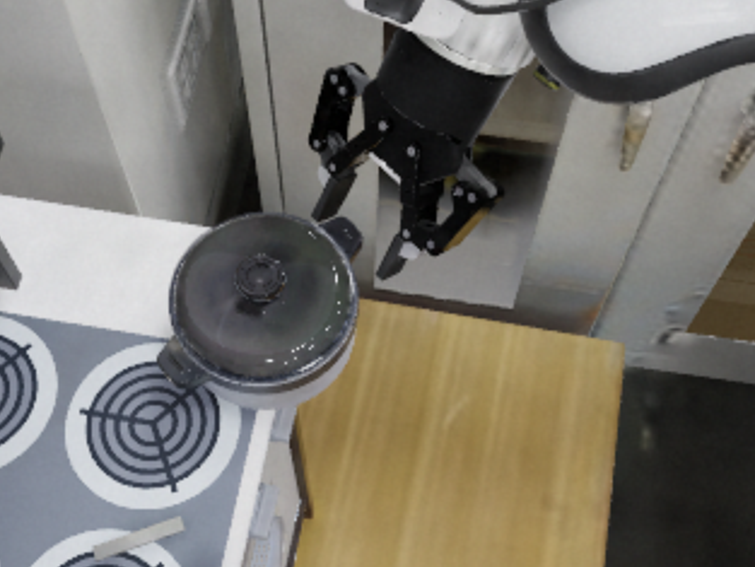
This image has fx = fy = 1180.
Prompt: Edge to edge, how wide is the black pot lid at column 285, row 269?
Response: Around 12.1 centimetres, I'd say.

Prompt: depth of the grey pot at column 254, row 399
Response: I'd estimate 76.9 centimetres.

